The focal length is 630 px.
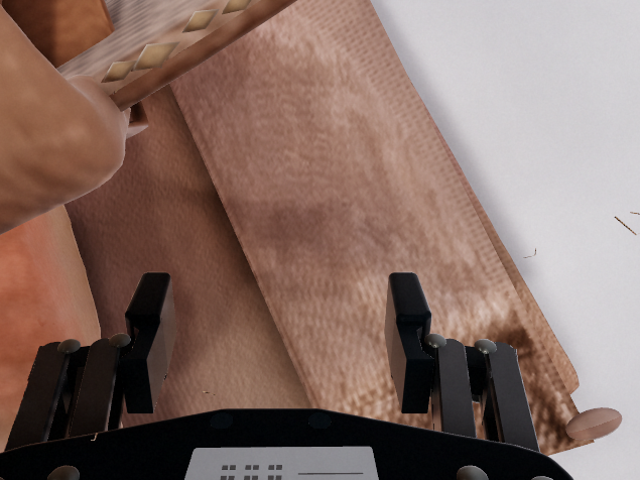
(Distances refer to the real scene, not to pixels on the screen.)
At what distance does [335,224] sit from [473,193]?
0.06 metres

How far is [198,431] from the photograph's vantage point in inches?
3.96

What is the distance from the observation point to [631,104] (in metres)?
0.25

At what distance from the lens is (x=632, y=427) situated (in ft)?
0.73

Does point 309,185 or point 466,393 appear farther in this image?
point 309,185

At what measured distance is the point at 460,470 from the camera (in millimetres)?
94

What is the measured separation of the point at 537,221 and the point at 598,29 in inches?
3.28

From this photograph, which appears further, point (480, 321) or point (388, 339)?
point (480, 321)

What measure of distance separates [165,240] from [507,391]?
14.3cm

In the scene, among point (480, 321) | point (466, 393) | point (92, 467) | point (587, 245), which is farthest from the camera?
point (587, 245)

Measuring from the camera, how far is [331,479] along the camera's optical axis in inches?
3.64

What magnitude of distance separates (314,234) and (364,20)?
0.242 ft

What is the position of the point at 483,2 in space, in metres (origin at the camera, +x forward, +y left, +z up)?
(0.254, -0.065, 0.095)

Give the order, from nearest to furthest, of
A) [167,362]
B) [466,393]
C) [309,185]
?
1. [466,393]
2. [167,362]
3. [309,185]

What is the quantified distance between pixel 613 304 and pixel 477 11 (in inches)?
4.86

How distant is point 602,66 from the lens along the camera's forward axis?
25.0cm

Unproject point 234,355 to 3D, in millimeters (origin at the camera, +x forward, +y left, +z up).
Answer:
(218, 30, -40)

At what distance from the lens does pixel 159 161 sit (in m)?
0.23

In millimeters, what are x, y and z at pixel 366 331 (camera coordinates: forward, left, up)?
(205, -15, -30)

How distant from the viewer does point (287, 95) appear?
8.57 inches

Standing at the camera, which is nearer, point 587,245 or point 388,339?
point 388,339

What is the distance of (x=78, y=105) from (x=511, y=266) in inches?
8.40

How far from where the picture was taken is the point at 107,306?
0.721ft
